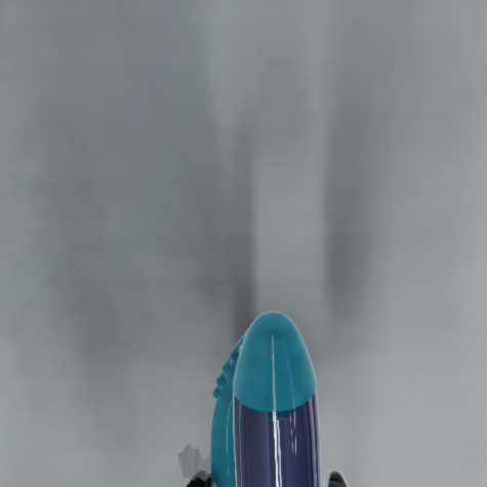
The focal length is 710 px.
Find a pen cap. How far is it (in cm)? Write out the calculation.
Position in the image: (259, 481)
Opposite edges: (211, 433), (319, 433)
Size in pixels = 319 − 211 = 108 px
Actual size ≈ 1.5 cm
Depth = focal length × actual size ÷ size in pixels = 710 × 1.5 ÷ 108 = 9.9 cm
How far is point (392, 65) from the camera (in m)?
0.104
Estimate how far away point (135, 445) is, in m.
0.134
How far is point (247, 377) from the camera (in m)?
0.086
